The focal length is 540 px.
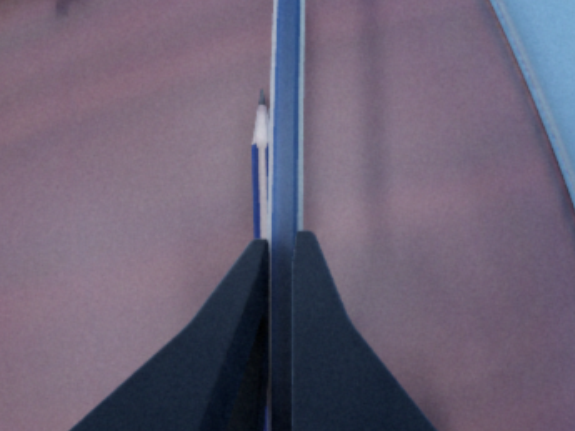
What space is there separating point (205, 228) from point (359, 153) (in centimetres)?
5.3

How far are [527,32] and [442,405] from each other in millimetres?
124

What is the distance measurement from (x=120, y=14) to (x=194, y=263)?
0.093 meters

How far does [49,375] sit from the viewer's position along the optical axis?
0.534ft

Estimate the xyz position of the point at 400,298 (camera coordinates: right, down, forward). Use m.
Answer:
(0.034, 0.025, 0.159)

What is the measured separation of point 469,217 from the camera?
161mm

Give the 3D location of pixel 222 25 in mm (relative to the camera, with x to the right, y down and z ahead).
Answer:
(-23, -64, 175)

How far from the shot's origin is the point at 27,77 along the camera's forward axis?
0.178 m

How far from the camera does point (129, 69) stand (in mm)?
175

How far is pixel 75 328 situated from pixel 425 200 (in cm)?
11.9

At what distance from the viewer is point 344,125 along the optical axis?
0.167 m

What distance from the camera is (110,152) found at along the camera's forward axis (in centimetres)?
17.2

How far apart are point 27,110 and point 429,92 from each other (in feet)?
0.456

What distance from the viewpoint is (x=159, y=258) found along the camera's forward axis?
0.165m

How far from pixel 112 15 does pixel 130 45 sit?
0.016 m

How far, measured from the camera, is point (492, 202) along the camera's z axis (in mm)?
161

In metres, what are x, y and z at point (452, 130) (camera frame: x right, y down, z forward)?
(0.052, -0.027, 0.165)

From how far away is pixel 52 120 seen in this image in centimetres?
17.5
